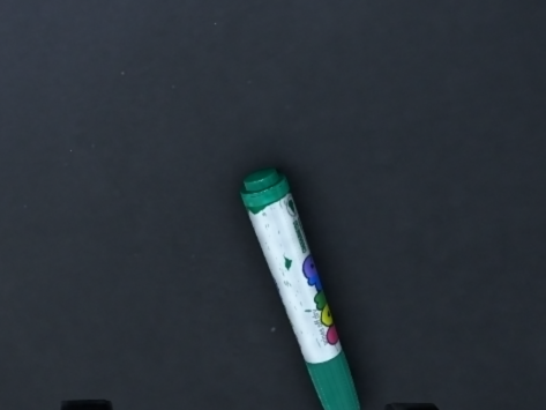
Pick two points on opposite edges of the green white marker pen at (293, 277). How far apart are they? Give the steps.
Real span ~ 8.9 cm
Edge pixels: (258, 170), (322, 362)
Span in pixels = sqrt((322 - 258)**2 + (362 - 170)**2) = 202 px
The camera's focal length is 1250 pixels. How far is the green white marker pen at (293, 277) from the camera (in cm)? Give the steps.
Distance from the camera = focal length * real span / span in pixels = 1250 * 8.9 / 202 = 55.1 cm
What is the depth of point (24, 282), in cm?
57.3
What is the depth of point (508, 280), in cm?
52.4
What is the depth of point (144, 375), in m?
0.581
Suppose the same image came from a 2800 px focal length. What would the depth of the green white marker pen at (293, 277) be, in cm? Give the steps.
Distance from the camera = focal length * real span / span in pixels = 2800 * 8.9 / 202 = 123.4 cm
